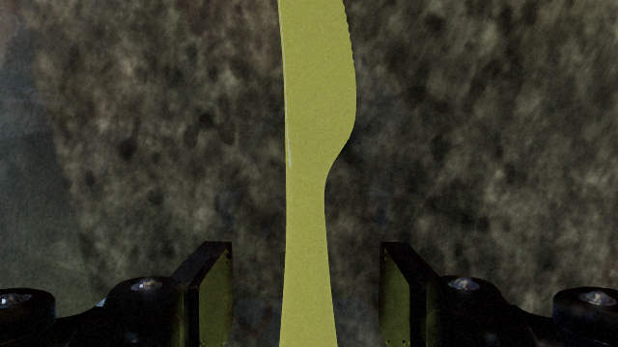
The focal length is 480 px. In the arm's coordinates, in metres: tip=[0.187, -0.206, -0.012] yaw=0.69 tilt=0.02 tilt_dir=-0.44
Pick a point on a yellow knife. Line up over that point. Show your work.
Yellow knife: at (326, 120)
Spot straight below the gripper: (306, 256)
Offset right in the picture: about 0.006 m
Offset up in the picture: about 0.040 m
Picture right, in the arm's axes = (cos(yaw), sin(yaw)) = (cos(0.69), sin(0.69)) = (0.771, 0.637)
Picture up, in the arm's axes = (-sin(yaw), cos(yaw)) = (-0.637, 0.771)
Move = offset right * picture right + offset up * picture up = 0.006 * (0.771, 0.637) + 0.040 * (-0.637, 0.771) = (-0.021, 0.035) m
Goal = tip + move = (0.187, -0.206) + (-0.021, 0.035) = (0.166, -0.171) m
Length of the move = sqrt((-0.021)^2 + 0.035^2) = 0.041 m
Lined up to begin with (within 0.02 m)? 0.041 >= 0.02, so no
